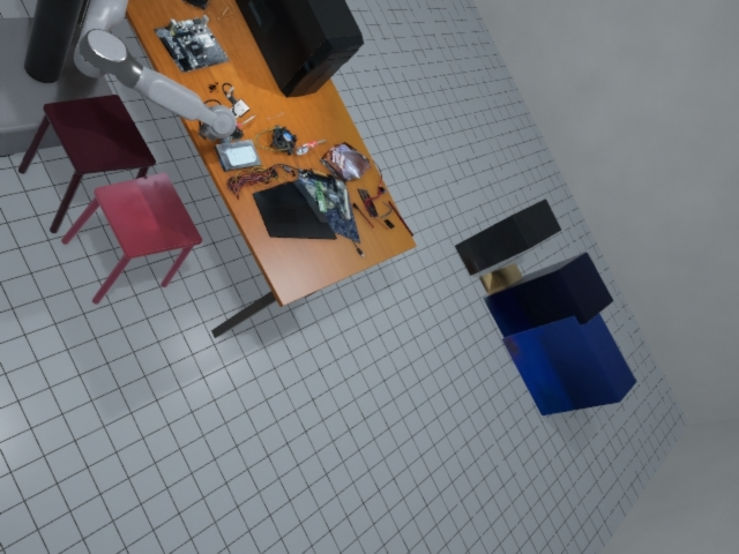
**Question:** Range to the blue motherboard at (336, 189), in cm?
**Answer:** Approximately 227 cm

**Question:** Does the dark maroon stool at (92, 144) fall at a range of less than 89 cm from the camera? Answer yes or no.
**Answer:** No

**Question:** Any idea how far point (121, 161) is from the silver hard drive at (241, 151), in cm?
**Answer:** Approximately 44 cm

